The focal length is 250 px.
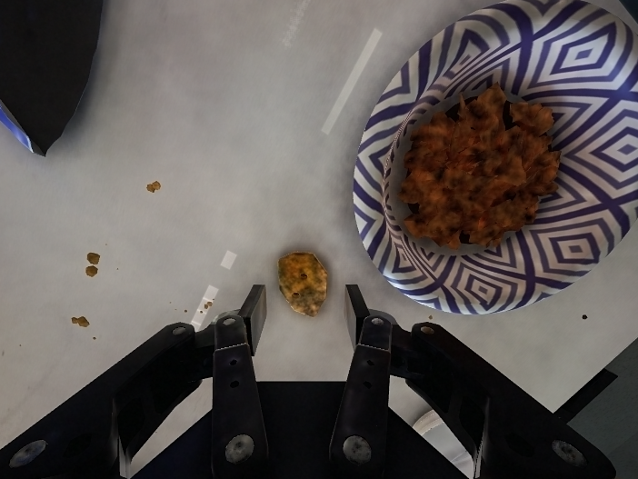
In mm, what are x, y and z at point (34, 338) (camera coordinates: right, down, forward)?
(-209, 73, 176)

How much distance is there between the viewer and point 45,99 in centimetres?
12.9

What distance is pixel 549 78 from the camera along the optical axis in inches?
5.18

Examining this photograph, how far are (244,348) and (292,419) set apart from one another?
2.7 cm

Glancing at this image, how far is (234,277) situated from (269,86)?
11.8 cm

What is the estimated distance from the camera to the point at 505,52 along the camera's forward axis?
119mm

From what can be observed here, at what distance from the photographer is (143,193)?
151 millimetres

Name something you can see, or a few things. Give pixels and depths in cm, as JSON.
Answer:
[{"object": "patterned paper bowl", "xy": [495, 201], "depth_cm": 15.0}]

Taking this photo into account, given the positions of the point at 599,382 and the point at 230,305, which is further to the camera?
the point at 599,382

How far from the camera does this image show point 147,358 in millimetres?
83

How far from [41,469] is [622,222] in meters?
0.234

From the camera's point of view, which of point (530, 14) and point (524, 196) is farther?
point (524, 196)

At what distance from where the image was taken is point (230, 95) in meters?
0.139

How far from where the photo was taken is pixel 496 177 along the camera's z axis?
0.462 feet

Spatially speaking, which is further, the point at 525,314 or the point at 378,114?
the point at 525,314

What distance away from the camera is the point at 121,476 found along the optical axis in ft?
0.190

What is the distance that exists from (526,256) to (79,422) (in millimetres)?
211

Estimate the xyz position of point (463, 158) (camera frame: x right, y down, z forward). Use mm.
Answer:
(76, -43, 138)
